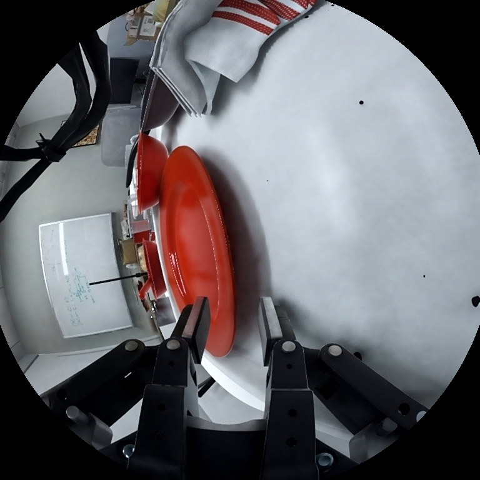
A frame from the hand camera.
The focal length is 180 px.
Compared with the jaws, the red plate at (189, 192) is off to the left.
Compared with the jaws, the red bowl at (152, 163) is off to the left.
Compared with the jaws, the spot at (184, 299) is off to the left.
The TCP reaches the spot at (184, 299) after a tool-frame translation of 8.4 cm left, 8.9 cm down and 13.8 cm forward.
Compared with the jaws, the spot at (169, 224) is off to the left.
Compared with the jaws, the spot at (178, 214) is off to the left.
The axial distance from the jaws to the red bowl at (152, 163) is 16.6 cm.
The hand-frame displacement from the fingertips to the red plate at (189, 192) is 5.6 cm left, 7.4 cm up and 11.5 cm forward.
